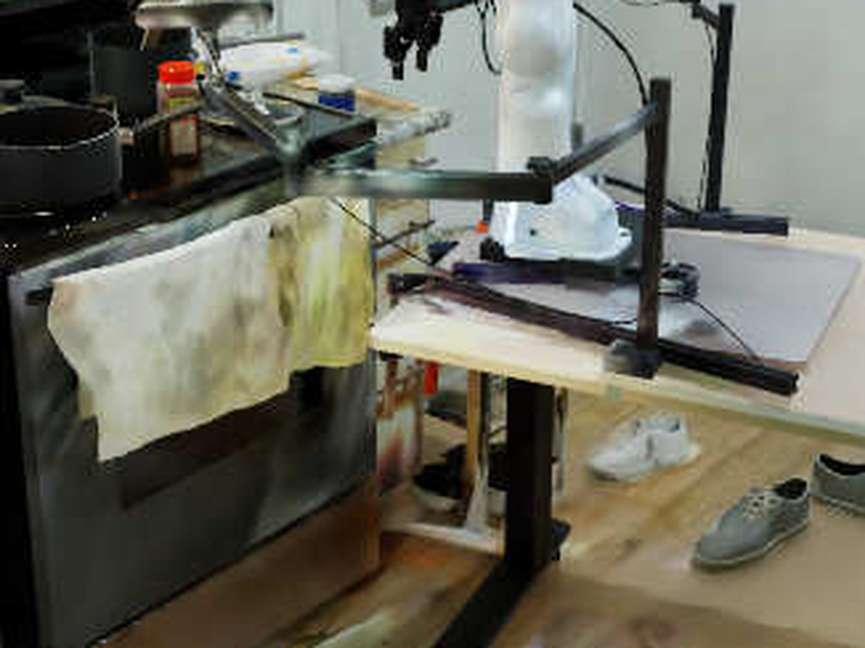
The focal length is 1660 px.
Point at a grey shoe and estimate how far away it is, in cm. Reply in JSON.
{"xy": [741, 548], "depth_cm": 314.4}
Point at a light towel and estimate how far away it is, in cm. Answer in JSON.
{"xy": [187, 322], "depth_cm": 245.2}
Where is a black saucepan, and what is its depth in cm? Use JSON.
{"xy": [19, 158], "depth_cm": 232.4}
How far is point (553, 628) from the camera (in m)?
2.98
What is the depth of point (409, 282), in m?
2.52
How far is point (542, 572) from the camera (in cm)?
303.5
